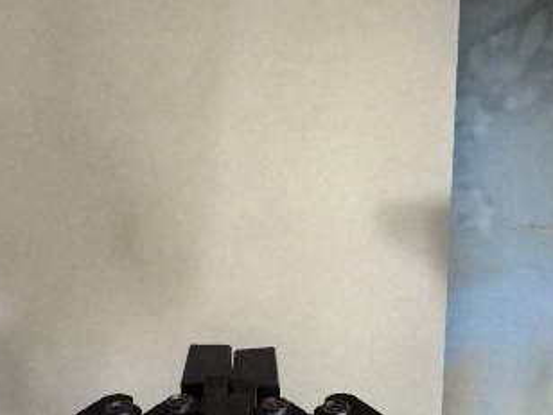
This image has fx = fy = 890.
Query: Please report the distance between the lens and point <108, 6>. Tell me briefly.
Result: Point <108, 6> sits 236 millimeters from the camera.
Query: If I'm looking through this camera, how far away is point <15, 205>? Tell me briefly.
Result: The camera is separated from point <15, 205> by 227 millimeters.
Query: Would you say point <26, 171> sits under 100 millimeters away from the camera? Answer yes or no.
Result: no
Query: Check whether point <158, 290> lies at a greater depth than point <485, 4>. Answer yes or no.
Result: no
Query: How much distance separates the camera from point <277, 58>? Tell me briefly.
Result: The picture puts point <277, 58> at a depth of 237 millimeters.
